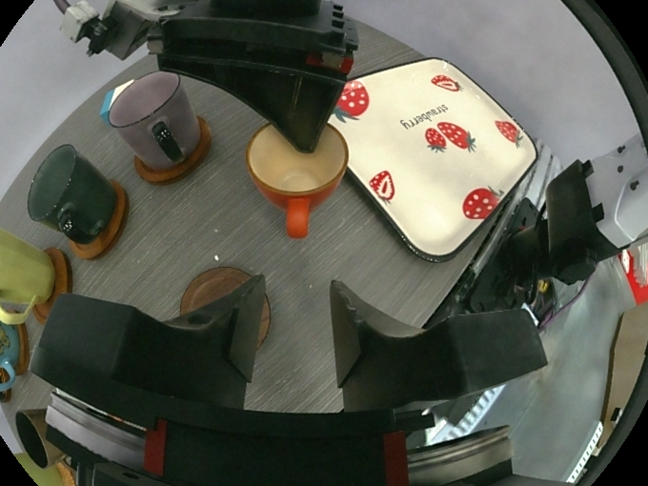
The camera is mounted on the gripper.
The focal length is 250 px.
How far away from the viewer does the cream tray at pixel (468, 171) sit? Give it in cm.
29.2 cm
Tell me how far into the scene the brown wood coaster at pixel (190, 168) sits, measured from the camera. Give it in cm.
25.4 cm
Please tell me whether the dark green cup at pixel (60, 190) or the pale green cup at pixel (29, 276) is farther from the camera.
the dark green cup
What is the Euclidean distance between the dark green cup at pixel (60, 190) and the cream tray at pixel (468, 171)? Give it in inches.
20.7 in
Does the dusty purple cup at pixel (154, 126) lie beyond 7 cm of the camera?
yes
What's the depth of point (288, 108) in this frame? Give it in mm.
142 mm
